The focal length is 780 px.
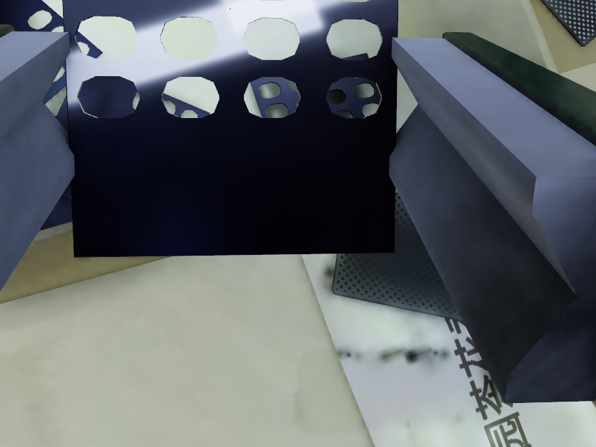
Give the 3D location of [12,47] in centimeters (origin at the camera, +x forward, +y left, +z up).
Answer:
(9.6, 3.5, 2.1)

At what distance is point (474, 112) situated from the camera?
7.1 centimetres

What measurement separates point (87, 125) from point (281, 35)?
0.601 ft

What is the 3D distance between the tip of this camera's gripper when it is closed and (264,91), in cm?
16.3

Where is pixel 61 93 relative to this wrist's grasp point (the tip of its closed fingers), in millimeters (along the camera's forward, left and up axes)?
(144, 69, 24)

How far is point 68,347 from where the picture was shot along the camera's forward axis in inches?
9.70

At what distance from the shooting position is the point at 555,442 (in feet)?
0.900

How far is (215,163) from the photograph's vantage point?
0.368 feet

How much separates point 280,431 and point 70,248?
0.102 metres

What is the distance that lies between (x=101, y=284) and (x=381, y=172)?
0.161 meters

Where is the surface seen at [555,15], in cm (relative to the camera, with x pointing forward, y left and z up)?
(32.2, -10.7, 8.7)

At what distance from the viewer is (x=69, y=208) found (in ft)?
0.818

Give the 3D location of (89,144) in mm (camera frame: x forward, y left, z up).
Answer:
(111, 29, 11)

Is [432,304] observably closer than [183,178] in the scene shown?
No

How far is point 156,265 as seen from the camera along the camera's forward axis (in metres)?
0.259

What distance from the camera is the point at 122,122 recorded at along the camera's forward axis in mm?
110

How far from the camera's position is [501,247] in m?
0.072

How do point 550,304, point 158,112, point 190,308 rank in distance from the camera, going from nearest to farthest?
1. point 550,304
2. point 158,112
3. point 190,308

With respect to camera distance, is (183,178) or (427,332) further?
(427,332)

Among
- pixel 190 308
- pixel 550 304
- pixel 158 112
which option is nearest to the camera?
pixel 550 304

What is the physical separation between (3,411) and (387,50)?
0.182 metres

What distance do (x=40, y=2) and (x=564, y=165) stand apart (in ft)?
0.798

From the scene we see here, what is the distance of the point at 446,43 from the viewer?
107 millimetres

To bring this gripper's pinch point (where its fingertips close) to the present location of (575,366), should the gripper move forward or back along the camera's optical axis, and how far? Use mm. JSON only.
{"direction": "back", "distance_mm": 54}

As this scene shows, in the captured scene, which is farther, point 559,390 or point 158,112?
point 158,112

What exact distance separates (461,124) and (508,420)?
221 mm

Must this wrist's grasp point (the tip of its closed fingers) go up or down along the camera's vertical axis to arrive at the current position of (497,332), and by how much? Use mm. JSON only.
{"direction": "down", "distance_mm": 28}
